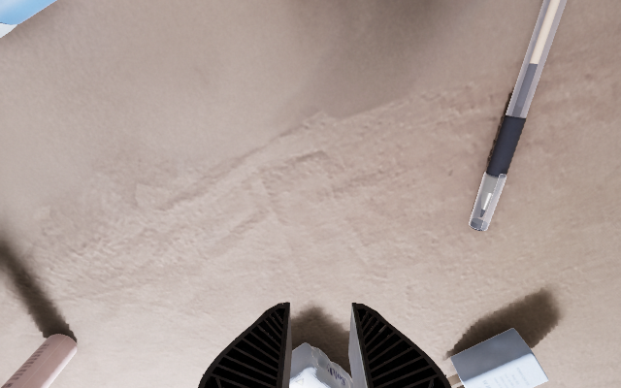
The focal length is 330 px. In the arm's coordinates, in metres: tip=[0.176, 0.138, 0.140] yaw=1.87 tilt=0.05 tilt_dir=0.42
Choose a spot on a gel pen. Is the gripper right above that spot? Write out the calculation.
Gel pen: at (500, 159)
Where the gripper would land: (316, 243)
Gap right in the picture ~ 0.095 m
Gap up in the picture ~ 0.056 m
Picture right, in the arm's axes = (cos(yaw), sin(yaw)) = (cos(1.87), sin(1.87)) = (-0.295, 0.956)
Picture up, in the arm's axes = (-sin(yaw), cos(yaw)) = (-0.956, -0.295)
Move = gap right * picture right + gap up * picture up = 0.095 * (-0.295, 0.956) + 0.056 * (-0.956, -0.295) = (-0.082, 0.074) m
Goal = tip + move = (0.176, 0.138) + (-0.082, 0.074) = (0.094, 0.212) m
Length of the move = sqrt((-0.082)**2 + 0.074**2) = 0.110 m
Lined up (within 0.02 m)? 0.110 >= 0.02, so no
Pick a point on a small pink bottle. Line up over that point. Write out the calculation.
Small pink bottle: at (40, 371)
Where the gripper would land: (316, 243)
Gap right in the picture ~ -0.170 m
Gap up in the picture ~ -0.072 m
Picture right, in the arm's axes = (cos(yaw), sin(yaw)) = (cos(1.87), sin(1.87)) = (-0.295, 0.956)
Picture up, in the arm's axes = (-sin(yaw), cos(yaw)) = (-0.956, -0.295)
Move = gap right * picture right + gap up * picture up = -0.170 * (-0.295, 0.956) + (-0.072) * (-0.956, -0.295) = (0.119, -0.141) m
Goal = tip + move = (0.176, 0.138) + (0.119, -0.141) = (0.295, -0.003) m
Length of the move = sqrt(0.119**2 + (-0.141)**2) = 0.185 m
Lined up before moving (within 0.02 m)? 0.185 >= 0.02, so no
